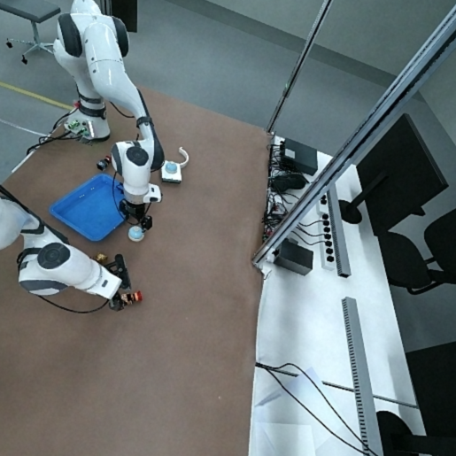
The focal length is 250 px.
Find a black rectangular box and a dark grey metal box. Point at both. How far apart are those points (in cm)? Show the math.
Black rectangular box: at (296, 156), depth ≈ 164.7 cm
Dark grey metal box: at (301, 255), depth ≈ 119.0 cm
Offset across the image ≈ 69.1 cm
Depth offset = 164.7 - 119.0 = 45.7 cm
Total distance = sqrt(offset across the image^2 + depth offset^2) = sqrt(69.1^2 + 45.7^2) = 82.8 cm
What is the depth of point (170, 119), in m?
1.615
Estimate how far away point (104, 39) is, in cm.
72.5
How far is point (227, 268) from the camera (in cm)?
112.1
